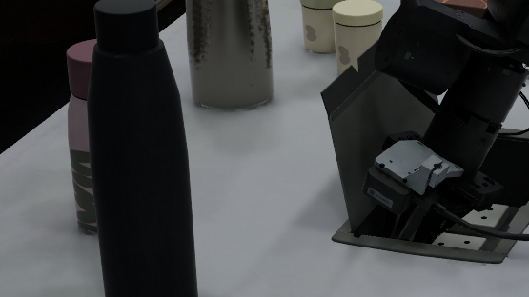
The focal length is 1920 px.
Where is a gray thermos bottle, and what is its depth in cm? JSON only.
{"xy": [242, 62], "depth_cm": 189.2}
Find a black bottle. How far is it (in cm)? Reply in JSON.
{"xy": [151, 288], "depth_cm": 149.5}
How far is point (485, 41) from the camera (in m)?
1.632
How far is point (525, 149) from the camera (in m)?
1.847
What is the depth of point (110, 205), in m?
1.467
